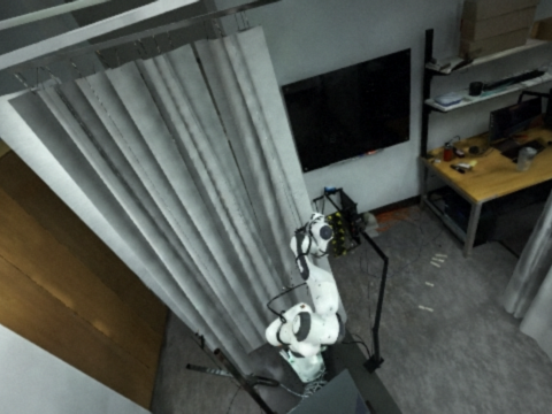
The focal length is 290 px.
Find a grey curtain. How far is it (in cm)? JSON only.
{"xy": [237, 273], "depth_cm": 190.4}
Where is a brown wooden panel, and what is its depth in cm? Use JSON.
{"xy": [70, 285], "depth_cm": 198.5}
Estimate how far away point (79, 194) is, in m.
1.539
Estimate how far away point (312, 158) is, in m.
2.920
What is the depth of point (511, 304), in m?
2.396
